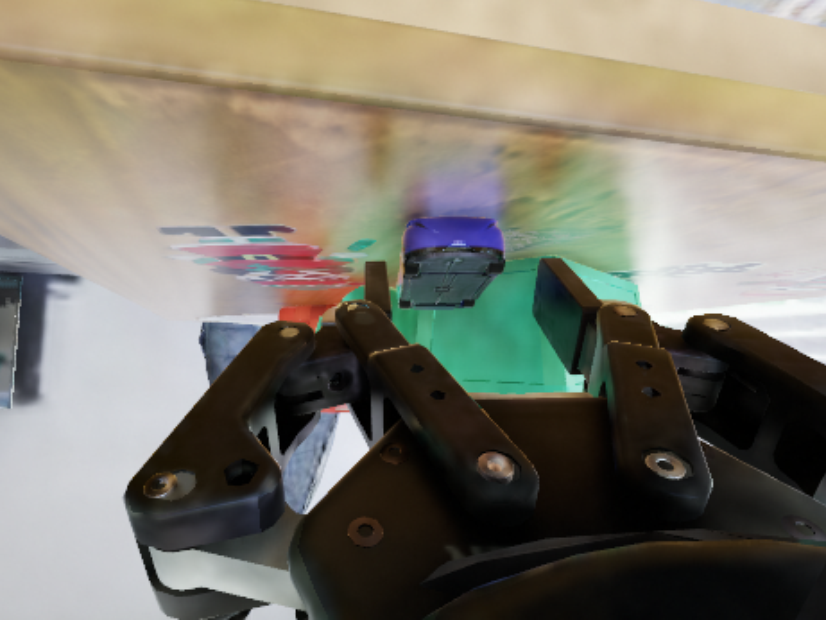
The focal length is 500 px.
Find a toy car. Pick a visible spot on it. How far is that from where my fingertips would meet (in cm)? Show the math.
Where the fingertips would meet: at (459, 282), depth ≈ 17.2 cm
Toy car: at (466, 267), depth ≈ 16.0 cm
Forward = object depth - fingertip depth = 16.0 - 17.2 = -1.2 cm
Right of the fingertips ≈ 0.0 cm
Down from the fingertips ≈ -0.4 cm
Distance = √(forward² + right² + down²) = √((-1.2)² + 0.0² + (-0.4)²) = 1.3 cm
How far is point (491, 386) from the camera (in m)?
0.217
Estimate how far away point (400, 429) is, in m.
0.092
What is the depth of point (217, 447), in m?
0.085
